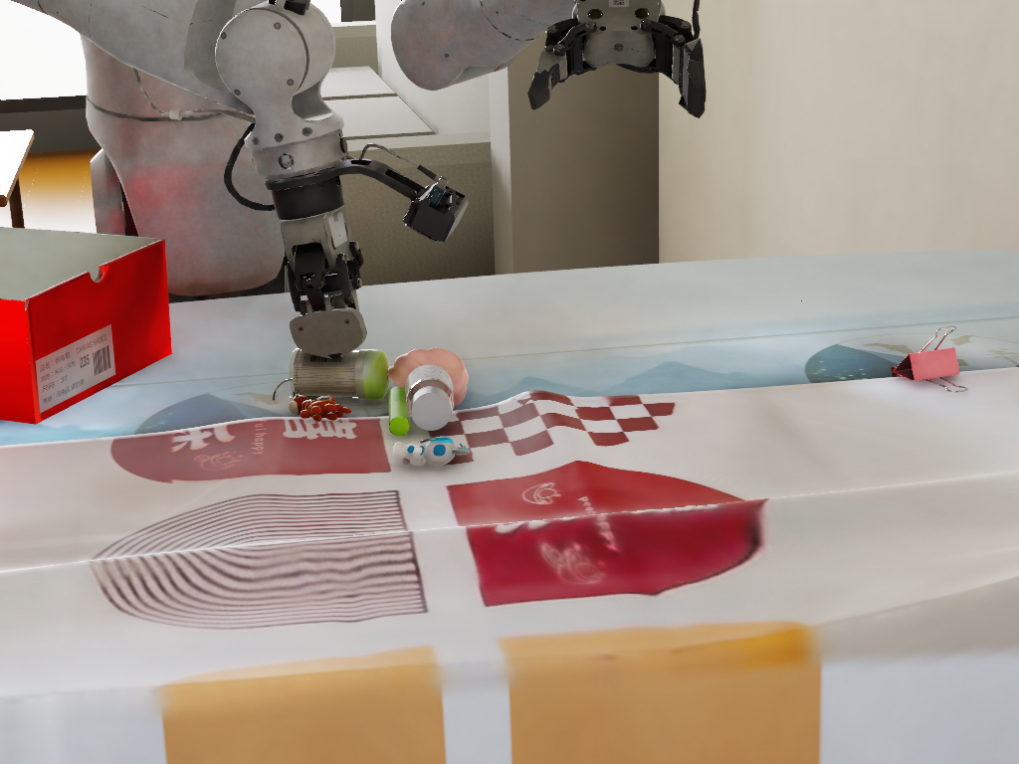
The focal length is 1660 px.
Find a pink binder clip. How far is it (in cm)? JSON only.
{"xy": [942, 360], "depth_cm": 141.5}
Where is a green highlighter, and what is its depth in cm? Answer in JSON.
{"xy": [403, 421], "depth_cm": 131.5}
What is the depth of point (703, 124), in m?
2.990
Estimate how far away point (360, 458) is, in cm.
127.5
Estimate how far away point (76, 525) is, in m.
1.164
